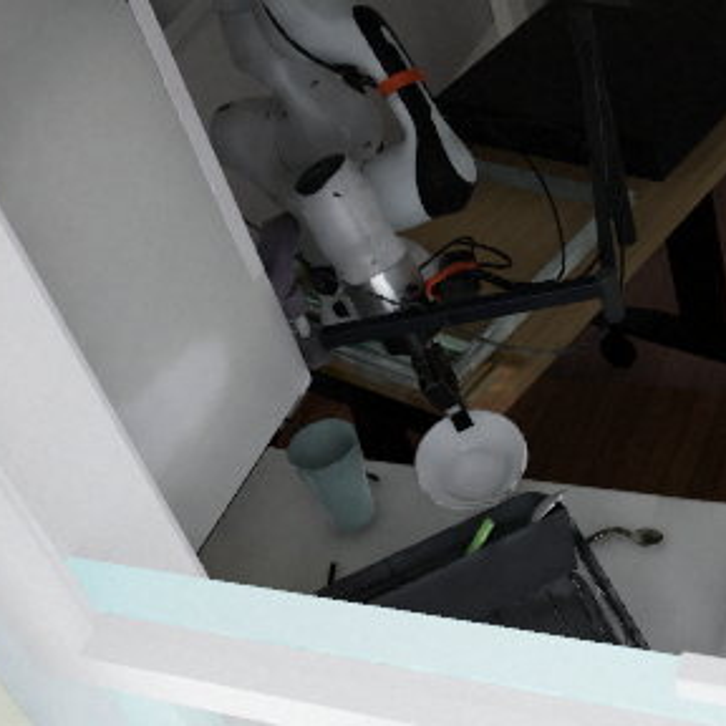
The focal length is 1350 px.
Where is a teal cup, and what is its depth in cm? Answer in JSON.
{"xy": [339, 452], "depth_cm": 170.1}
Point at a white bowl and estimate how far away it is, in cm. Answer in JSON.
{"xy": [470, 467], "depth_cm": 163.0}
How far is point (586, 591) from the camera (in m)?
1.484
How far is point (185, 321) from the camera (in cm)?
101.6
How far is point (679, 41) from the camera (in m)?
2.385
